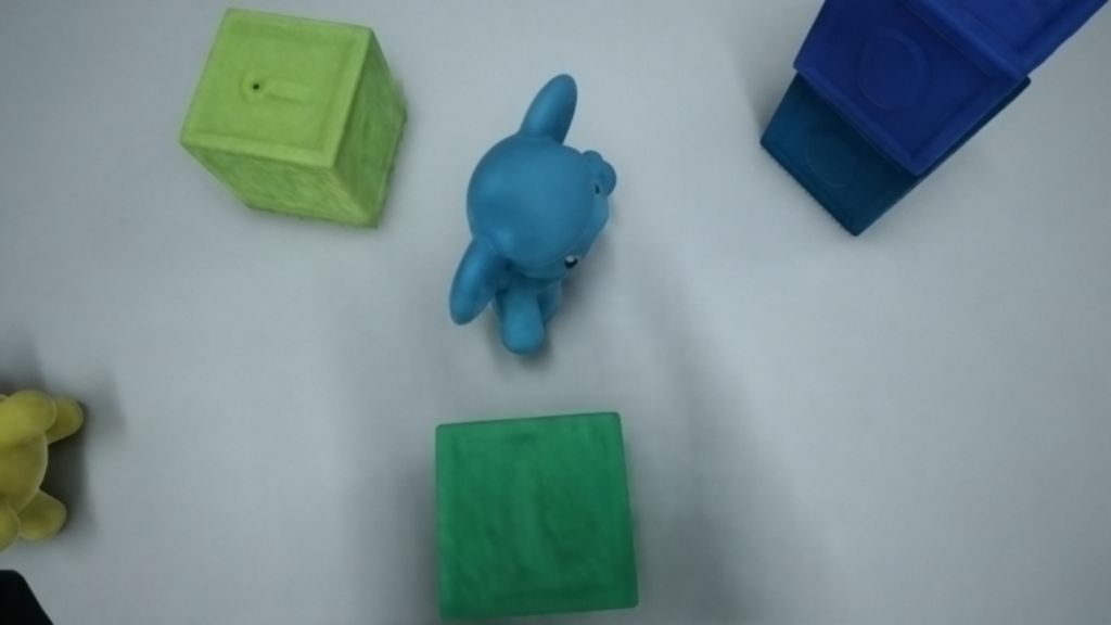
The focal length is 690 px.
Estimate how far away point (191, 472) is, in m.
0.251
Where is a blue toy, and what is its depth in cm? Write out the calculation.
Location: (516, 250)
Opposite edges: (470, 176), (592, 243)
Span in the image = √((592 − 470)² + (243 − 176)²) = 139 px
Actual span ≈ 4.1 cm
Depth = focal length × actual span / span in the image = 690 × 4.1 / 139 = 20.4 cm
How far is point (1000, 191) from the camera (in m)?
0.273
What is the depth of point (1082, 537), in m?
0.238
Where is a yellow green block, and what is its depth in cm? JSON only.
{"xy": [334, 148], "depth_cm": 22.4}
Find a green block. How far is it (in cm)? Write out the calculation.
Location: (569, 493)
Opposite edges: (525, 417), (539, 614)
Span in the image = √((539 − 525)² + (614 − 417)²) = 197 px
Actual span ≈ 5.3 cm
Depth = focal length × actual span / span in the image = 690 × 5.3 / 197 = 18.6 cm
